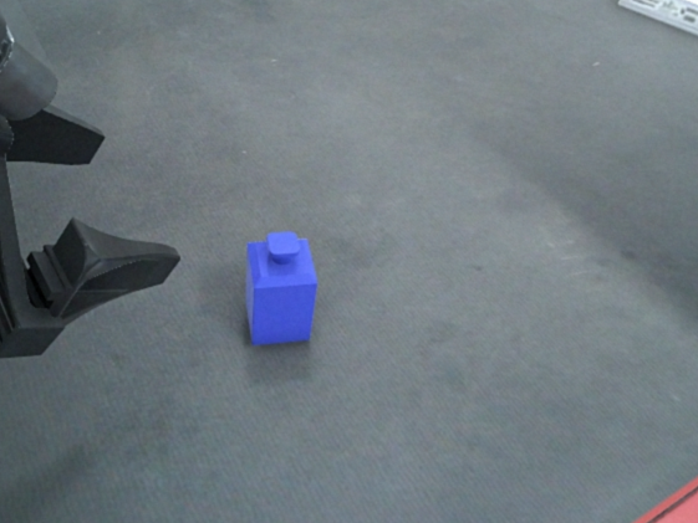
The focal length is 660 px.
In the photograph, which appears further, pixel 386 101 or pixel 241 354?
pixel 386 101

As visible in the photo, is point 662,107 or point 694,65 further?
point 694,65

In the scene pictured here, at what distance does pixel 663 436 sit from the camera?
1.650 ft

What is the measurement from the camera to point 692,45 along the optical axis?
0.988m

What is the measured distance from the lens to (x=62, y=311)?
10.80 inches

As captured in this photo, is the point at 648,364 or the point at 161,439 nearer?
the point at 161,439

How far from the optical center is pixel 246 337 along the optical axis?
20.39 inches

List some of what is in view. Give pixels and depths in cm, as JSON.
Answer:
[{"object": "blue bottle shaped block", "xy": [285, 285], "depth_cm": 46.7}]

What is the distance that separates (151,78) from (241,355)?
1.303 ft

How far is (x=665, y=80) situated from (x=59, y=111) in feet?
2.705

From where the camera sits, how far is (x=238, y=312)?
1.751 feet

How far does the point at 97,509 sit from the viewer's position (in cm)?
41.3

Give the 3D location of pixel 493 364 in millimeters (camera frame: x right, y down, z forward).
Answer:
(116, 83, 530)

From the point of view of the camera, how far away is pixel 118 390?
1.548ft

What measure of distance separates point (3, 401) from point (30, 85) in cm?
30.9

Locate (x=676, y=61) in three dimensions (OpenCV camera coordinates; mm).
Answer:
(470, -288, 944)

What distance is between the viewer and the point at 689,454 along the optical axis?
0.495m

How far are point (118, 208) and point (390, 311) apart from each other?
264 mm
